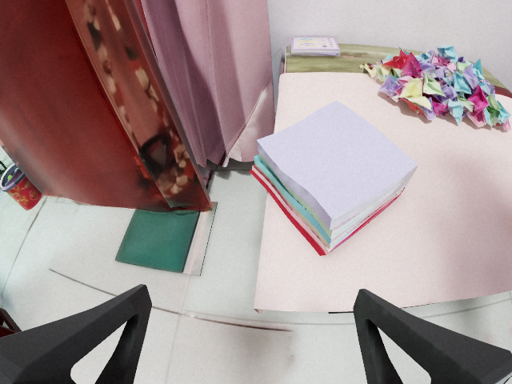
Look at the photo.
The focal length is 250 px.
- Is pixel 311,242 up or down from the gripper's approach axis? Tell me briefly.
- It's down.
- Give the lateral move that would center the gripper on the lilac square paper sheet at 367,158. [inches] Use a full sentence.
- The lateral shift required before the jaws line up with the lilac square paper sheet is 4.8 inches right.
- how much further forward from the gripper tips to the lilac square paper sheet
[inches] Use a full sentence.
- The axial distance from the jaws to the lilac square paper sheet is 6.5 inches.
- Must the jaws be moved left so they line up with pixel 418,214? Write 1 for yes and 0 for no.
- 0
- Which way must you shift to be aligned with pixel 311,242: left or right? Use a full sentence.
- For alignment with pixel 311,242, the direction of travel is right.
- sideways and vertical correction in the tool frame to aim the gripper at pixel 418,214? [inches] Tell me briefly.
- It's 8.4 inches right and 1.5 inches down.
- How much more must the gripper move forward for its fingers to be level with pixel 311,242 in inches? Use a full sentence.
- Counting only the direction the gripper points, pixel 311,242 is ahead of the jaw tips by 6.3 inches.
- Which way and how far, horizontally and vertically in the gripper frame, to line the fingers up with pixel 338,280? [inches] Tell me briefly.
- Move the gripper 3.5 inches right and 3.6 inches down.
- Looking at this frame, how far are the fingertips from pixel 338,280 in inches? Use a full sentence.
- Measured at the fingertips, my distance to pixel 338,280 is 6.8 inches.
